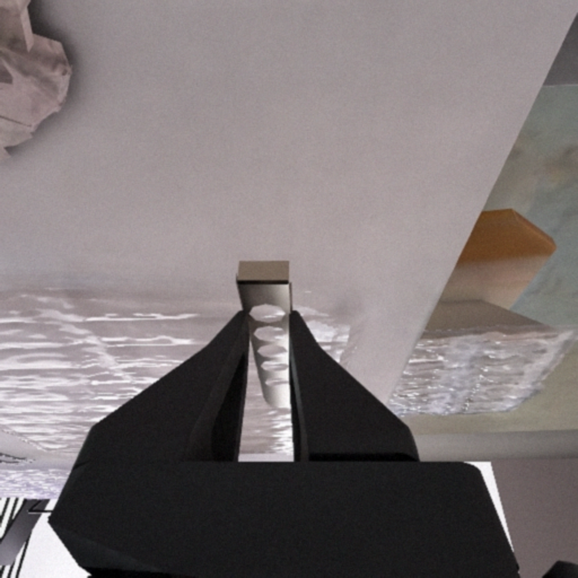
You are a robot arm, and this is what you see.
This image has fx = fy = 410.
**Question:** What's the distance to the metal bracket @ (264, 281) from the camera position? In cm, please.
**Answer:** Estimated at 12.5 centimeters.

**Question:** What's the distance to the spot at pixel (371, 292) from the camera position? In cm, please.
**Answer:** Estimated at 25.9 centimeters.

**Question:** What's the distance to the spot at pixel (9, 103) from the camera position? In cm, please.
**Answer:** Estimated at 14.2 centimeters.

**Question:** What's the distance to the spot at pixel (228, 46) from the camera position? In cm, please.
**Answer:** Estimated at 13.6 centimeters.

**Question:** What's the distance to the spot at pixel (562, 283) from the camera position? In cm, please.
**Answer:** Estimated at 162.9 centimeters.

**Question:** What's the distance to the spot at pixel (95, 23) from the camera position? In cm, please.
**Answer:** Estimated at 13.0 centimeters.

